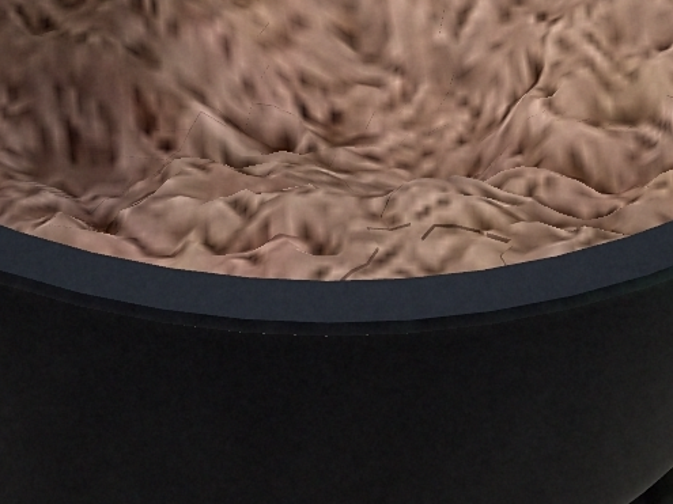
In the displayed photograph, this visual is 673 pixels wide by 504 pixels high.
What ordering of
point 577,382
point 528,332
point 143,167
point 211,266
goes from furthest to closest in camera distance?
point 143,167 → point 211,266 → point 577,382 → point 528,332

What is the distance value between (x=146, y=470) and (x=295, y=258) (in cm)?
6.4

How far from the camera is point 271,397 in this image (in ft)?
1.178

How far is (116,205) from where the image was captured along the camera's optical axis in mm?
475

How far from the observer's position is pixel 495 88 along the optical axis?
0.492m

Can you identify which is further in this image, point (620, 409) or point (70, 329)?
point (620, 409)

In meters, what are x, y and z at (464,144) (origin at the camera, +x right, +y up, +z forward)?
(0.020, 0.017, 0.494)

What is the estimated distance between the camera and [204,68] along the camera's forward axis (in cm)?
49.0

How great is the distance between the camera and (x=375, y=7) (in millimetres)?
501

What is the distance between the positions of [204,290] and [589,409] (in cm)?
7.1

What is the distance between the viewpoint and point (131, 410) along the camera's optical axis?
0.369 metres

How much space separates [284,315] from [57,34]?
0.167 metres

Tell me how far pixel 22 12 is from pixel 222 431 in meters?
0.137

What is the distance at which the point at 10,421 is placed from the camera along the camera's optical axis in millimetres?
388

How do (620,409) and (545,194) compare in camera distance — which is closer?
(620,409)

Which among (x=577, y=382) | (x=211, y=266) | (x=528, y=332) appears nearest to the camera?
(x=528, y=332)

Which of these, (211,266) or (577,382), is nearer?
(577,382)

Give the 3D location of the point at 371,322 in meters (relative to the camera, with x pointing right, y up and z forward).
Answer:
(0.004, -0.007, 0.330)

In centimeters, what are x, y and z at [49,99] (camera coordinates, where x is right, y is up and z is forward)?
(-4.4, 2.3, 48.3)

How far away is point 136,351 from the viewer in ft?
1.150

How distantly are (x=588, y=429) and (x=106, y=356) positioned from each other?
0.070m

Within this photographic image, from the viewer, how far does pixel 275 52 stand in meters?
0.496

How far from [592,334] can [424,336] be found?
0.076 feet
